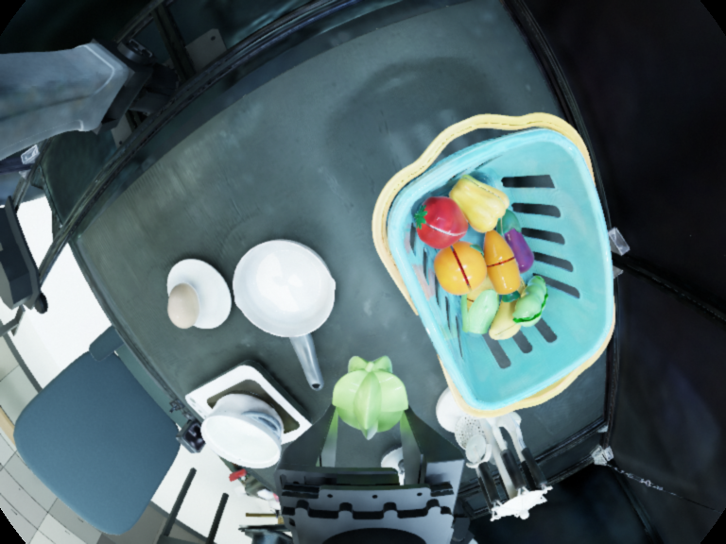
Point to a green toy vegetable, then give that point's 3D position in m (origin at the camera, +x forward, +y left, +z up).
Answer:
(532, 305), at (0.275, -0.176, -0.035)

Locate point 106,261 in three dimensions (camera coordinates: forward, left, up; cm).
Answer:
(34.4, 39.9, 1.7)

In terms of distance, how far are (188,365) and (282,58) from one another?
0.450 meters

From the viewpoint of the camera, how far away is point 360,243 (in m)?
0.337

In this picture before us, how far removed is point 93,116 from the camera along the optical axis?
0.471 feet

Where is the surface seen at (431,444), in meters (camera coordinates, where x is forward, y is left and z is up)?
(0.140, -0.037, -0.093)

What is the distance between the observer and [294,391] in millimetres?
412

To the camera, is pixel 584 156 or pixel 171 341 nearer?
pixel 584 156

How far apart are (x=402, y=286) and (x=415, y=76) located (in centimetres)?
23.1

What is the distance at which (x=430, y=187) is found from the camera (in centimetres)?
19.2

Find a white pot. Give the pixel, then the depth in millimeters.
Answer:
(243,433), 397 millimeters

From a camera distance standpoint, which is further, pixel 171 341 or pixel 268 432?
pixel 171 341

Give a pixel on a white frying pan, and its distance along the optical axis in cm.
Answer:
(286, 304), 36.0 cm

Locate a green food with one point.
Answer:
(373,383)

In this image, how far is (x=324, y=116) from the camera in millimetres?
290

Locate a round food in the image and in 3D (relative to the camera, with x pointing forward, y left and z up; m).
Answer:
(182, 294), at (0.320, 0.221, -0.027)

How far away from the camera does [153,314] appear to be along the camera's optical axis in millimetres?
372

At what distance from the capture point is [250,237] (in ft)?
1.098

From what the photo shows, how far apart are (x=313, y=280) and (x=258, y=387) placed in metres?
0.170

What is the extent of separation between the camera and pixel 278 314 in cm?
36.2

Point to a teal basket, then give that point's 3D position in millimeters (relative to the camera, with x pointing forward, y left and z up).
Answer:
(575, 338), at (263, -231, -73)

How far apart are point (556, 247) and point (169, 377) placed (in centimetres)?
59.0
